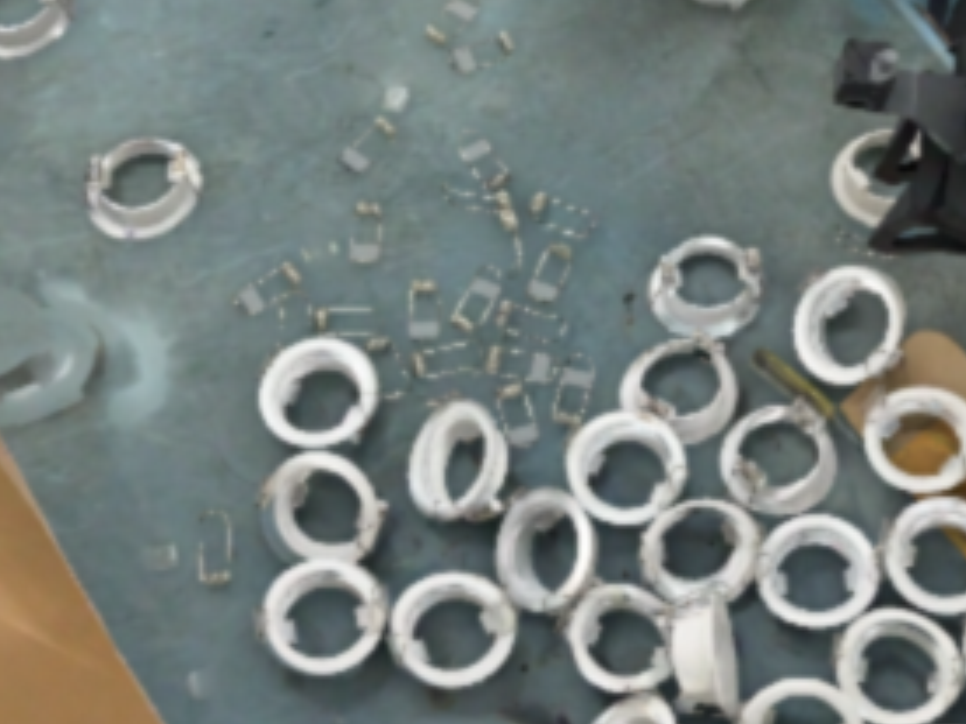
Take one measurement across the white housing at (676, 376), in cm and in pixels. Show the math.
True size ≈ 5.7 cm
Edge pixels: (642, 356), (734, 411)
Size in the image = √((734 - 642)² + (411 - 356)²) = 107 px
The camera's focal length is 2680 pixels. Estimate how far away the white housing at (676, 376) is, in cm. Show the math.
Depth = focal length × true size / size in the image = 2680 × 5.7 / 107 = 142.8 cm
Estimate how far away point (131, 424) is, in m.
1.428
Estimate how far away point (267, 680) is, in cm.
135.4
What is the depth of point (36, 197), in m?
1.501
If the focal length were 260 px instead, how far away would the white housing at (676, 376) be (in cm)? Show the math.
Depth = focal length × true size / size in the image = 260 × 5.7 / 107 = 13.9 cm
